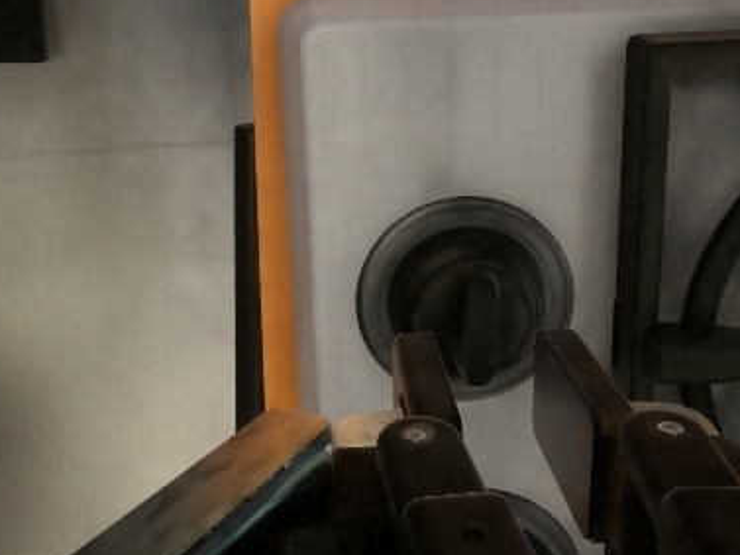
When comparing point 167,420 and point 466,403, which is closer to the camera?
point 466,403

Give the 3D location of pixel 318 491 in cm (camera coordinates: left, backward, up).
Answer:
(0.6, -11.7, -2.7)

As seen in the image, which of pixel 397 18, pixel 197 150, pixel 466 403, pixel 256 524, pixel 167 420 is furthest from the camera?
pixel 167 420

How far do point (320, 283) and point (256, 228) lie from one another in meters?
0.075

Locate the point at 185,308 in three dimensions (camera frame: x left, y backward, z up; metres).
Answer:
(0.168, -0.837, -0.028)

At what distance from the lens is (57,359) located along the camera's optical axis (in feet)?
2.780

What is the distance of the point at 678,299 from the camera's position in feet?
0.721

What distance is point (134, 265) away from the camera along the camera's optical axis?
2.694ft

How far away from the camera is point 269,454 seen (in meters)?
0.115

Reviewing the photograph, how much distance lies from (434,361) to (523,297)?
52 mm

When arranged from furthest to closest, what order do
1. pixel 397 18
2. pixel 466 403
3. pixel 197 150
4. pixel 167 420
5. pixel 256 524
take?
pixel 167 420, pixel 197 150, pixel 466 403, pixel 397 18, pixel 256 524

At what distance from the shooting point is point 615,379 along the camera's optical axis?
223mm

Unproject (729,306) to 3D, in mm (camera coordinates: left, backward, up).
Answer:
(-85, -220, -7)

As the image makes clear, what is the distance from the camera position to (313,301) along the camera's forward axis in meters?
0.217

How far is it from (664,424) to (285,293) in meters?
0.120

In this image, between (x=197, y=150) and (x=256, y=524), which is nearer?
(x=256, y=524)

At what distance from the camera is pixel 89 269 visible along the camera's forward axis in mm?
820

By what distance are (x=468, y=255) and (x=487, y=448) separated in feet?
0.180

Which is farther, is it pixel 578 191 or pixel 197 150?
pixel 197 150

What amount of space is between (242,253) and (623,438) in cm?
17.7

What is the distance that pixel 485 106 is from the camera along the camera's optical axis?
20.3 centimetres

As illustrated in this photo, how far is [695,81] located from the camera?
20.3 cm

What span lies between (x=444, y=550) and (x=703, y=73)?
0.145 metres
